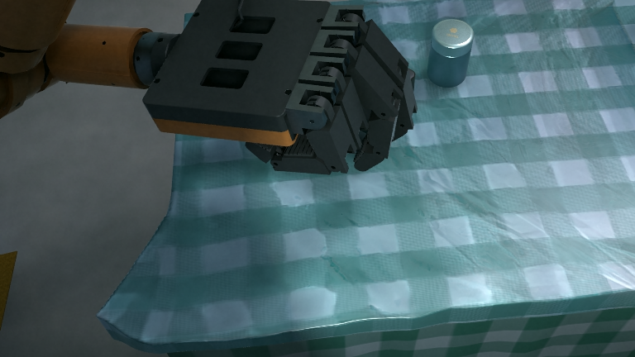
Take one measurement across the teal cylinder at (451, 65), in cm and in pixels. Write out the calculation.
Real size ≈ 4.3 cm
Edge pixels: (428, 61), (467, 69)
Size in the image = √((467 - 428)² + (69 - 61)²) = 40 px
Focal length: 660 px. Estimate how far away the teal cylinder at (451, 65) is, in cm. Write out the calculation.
Distance = focal length · real size / size in the image = 660 · 4.3 / 40 = 71.0 cm
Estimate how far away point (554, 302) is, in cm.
58.6
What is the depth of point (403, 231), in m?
0.63
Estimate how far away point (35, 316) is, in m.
1.33
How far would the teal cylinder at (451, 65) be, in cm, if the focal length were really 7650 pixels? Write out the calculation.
Distance = focal length · real size / size in the image = 7650 · 4.3 / 40 = 822.4 cm
